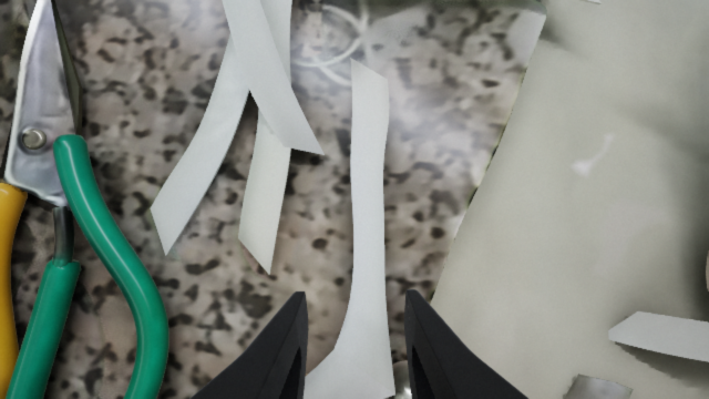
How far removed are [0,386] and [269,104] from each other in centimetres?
14.1

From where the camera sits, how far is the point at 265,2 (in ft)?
0.492

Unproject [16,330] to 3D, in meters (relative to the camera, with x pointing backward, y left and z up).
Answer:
(-0.141, 0.130, -0.051)

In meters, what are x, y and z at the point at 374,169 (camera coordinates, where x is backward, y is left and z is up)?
(-0.148, -0.008, 0.012)

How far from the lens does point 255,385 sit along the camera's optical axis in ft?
0.204

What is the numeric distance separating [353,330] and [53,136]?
0.451 ft

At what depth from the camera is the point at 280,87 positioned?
14.2 cm

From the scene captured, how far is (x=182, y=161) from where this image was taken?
0.493 ft

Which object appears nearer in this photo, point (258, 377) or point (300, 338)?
point (258, 377)

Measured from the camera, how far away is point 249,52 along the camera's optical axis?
13.9cm

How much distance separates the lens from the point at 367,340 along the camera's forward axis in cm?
13.1

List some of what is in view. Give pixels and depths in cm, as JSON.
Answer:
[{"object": "white angled strip", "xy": [356, 366], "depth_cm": 12.8}, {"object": "scissors", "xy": [52, 115], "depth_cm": 14.3}]

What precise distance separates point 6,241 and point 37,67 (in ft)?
0.225

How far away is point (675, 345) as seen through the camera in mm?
158

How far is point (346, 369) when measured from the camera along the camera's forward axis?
12.8 centimetres

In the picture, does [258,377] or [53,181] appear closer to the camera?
[258,377]

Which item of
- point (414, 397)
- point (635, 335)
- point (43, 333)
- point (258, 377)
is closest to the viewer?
point (258, 377)

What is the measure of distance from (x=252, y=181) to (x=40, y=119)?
8.4cm
